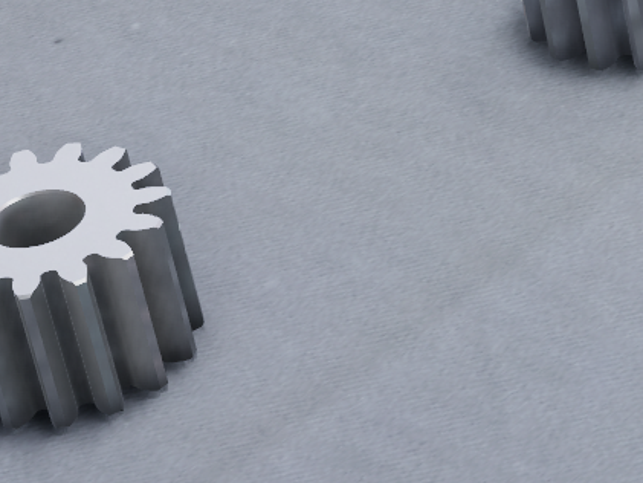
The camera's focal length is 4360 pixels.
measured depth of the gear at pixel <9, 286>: 665 millimetres
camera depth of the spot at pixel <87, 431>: 671 millimetres
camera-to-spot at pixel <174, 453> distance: 662 millimetres
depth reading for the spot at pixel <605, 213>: 692 millimetres
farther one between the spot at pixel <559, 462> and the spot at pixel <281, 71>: the spot at pixel <281, 71>
